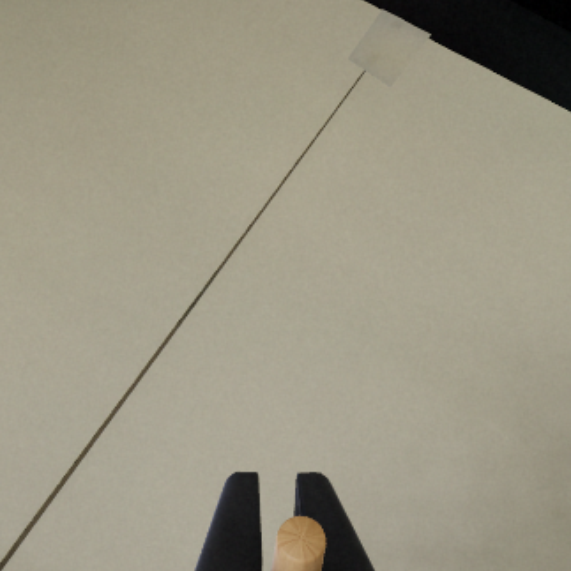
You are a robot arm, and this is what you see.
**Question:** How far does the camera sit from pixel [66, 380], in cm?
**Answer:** 39.6 centimeters.

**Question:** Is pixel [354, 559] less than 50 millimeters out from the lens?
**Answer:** Nope.

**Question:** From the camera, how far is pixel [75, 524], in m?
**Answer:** 0.362 meters.

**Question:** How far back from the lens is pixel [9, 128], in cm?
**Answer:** 46.9 centimeters.

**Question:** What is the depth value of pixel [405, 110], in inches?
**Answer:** 22.2 inches.

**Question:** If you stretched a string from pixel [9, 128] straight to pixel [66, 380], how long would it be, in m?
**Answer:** 0.141 meters.

